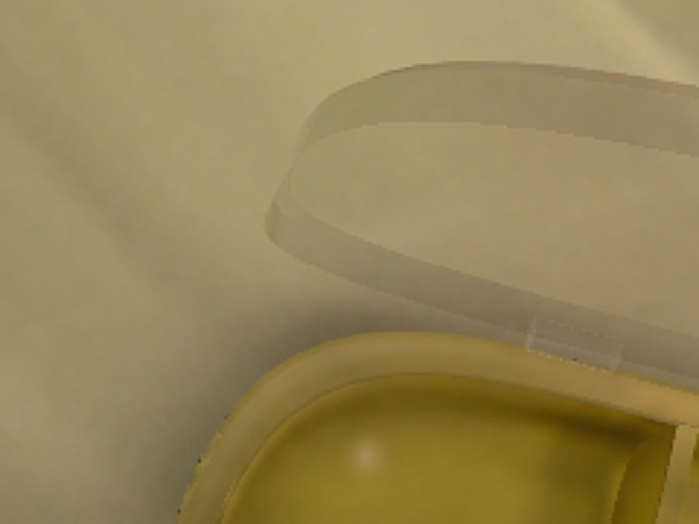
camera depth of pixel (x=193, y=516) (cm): 13.3
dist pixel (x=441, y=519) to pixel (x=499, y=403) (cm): 1.2
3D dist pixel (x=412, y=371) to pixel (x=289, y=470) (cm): 1.7
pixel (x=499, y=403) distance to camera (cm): 14.5
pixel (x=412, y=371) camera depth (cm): 13.6
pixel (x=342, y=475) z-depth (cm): 14.7
